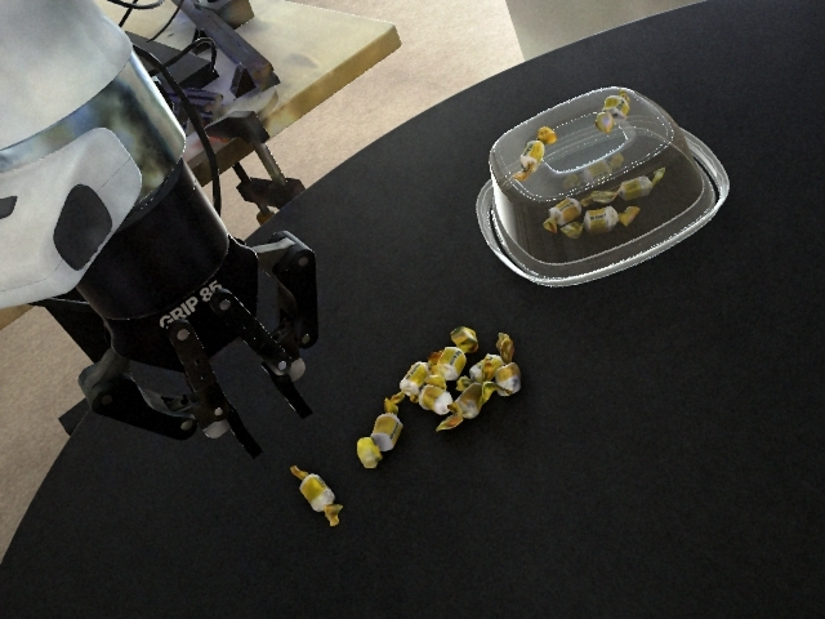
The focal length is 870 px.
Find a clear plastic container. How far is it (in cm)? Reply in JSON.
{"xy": [580, 231], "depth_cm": 61.3}
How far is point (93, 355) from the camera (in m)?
1.023
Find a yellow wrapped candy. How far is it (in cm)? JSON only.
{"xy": [313, 484], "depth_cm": 55.9}
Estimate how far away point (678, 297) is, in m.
0.582
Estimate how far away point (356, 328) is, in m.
0.683
